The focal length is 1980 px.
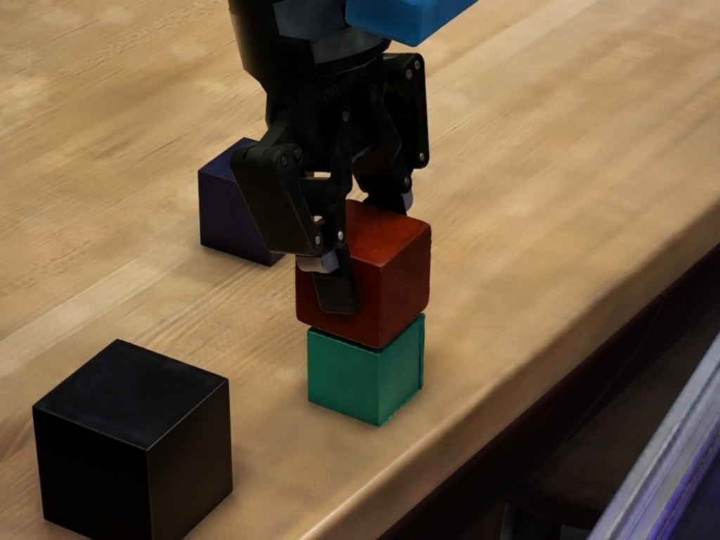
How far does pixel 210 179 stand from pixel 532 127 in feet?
0.847

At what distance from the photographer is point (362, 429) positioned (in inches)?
39.87

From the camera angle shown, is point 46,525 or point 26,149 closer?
point 46,525

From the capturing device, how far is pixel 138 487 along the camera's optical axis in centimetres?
90.0

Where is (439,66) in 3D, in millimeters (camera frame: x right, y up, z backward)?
(55, 141, -1374)

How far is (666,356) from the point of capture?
1.604 metres

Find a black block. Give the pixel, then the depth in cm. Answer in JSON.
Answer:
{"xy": [162, 453], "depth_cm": 89.7}

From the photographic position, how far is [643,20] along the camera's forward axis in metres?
1.441

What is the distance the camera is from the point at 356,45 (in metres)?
0.920

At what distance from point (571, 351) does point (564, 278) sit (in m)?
0.048

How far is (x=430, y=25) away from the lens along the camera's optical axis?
85.4 centimetres

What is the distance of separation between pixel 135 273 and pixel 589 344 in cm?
26.4

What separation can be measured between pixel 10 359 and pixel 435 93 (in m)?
0.401

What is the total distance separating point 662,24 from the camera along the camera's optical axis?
1.435 m

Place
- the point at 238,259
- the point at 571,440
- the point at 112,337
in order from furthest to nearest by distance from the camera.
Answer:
1. the point at 571,440
2. the point at 238,259
3. the point at 112,337

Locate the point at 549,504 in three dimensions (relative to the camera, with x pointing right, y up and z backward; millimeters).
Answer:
(139, -172, -1450)

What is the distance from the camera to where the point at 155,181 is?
1.232m

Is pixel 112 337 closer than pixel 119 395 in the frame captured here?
No
